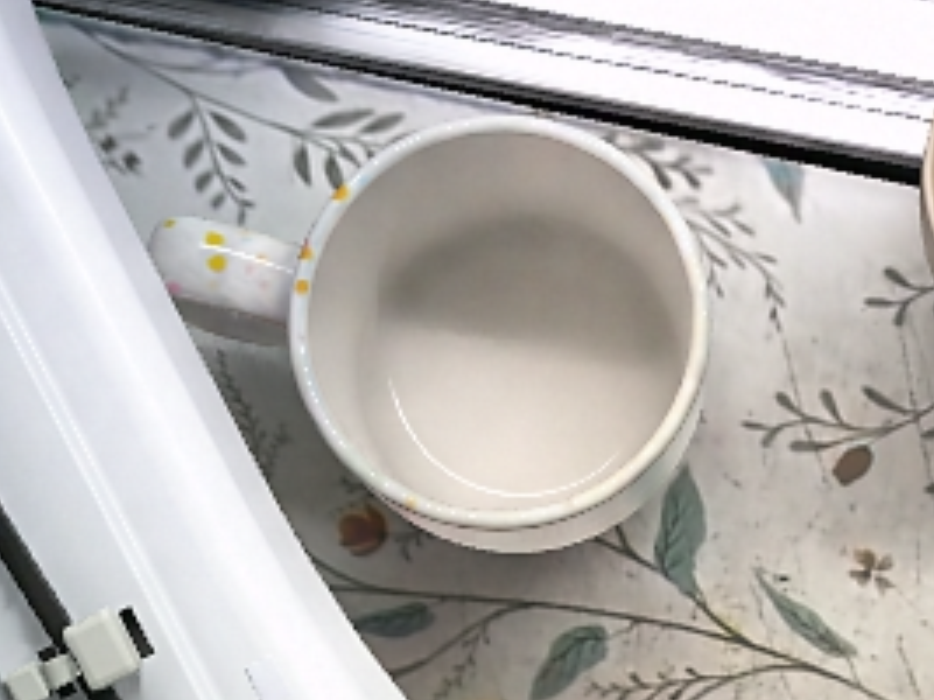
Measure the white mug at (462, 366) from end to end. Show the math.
Actual span ≈ 9.5 cm
Opposite edges: (387, 147), (526, 552)
Apparent span = √((526 - 387)² + (552 - 147)²) = 428 px
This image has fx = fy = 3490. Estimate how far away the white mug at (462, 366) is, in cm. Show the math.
Depth = focal length × actual span / apparent span = 3490 × 9.5 / 428 = 77.5 cm
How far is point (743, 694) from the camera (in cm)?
83.8
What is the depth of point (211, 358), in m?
0.841
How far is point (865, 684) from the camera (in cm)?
84.0
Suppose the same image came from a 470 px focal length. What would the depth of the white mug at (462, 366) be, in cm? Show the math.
Depth = focal length × actual span / apparent span = 470 × 9.5 / 428 = 10.4 cm
